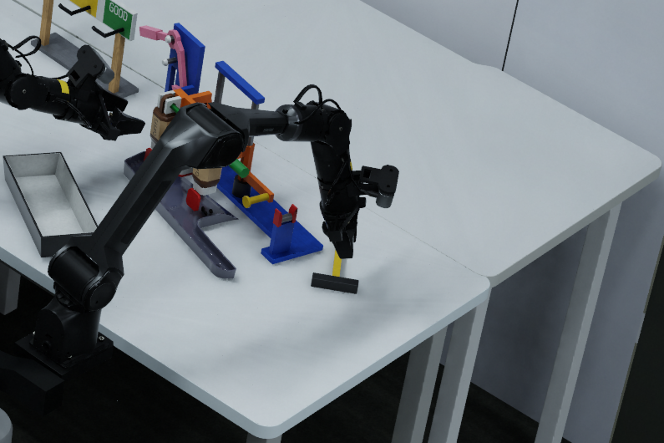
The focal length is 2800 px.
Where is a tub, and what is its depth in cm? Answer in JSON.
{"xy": [65, 218], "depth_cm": 455.7}
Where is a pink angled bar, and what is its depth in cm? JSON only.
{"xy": [154, 34], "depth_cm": 471.2}
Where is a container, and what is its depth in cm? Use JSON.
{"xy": [206, 184], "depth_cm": 458.1}
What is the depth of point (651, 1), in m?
4.97
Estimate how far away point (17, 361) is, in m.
4.20
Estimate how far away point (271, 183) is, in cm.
475.8
